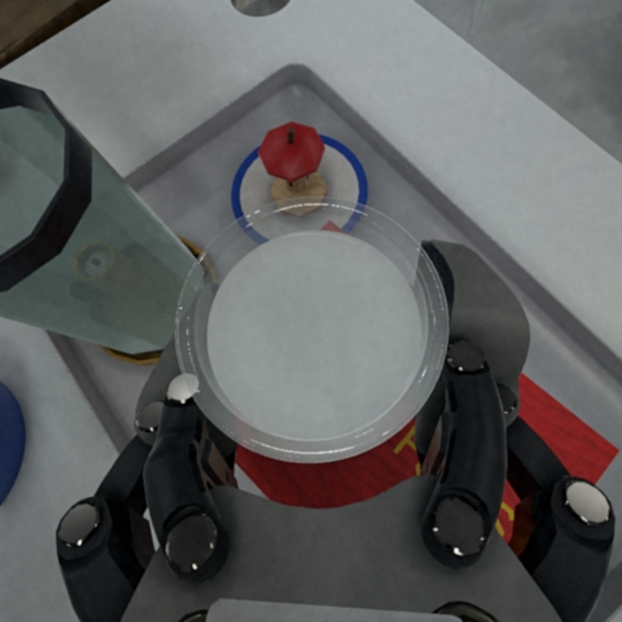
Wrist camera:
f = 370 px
<question>Camera distance of the spot at pixel (249,402)? Report lengths in centimetres.</question>
<answer>Approx. 8.3 cm</answer>
<question>Is the spot at pixel (582,327) nearer to the camera than the spot at pixel (616,53), or the other way round?</question>
<answer>The spot at pixel (582,327)</answer>
<question>Need the farther of the apple core near (286,155) and the spot at pixel (509,417) from the camera.</question>
<answer>The apple core near (286,155)</answer>
<question>Distance from camera: which is greater, the spot at pixel (519,11) or the spot at pixel (406,580)?</question>
<answer>The spot at pixel (519,11)</answer>
<question>please estimate depth for the spot at pixel (508,505)
Report lengths in centimetres.</question>
<answer>Approx. 15.4 cm</answer>
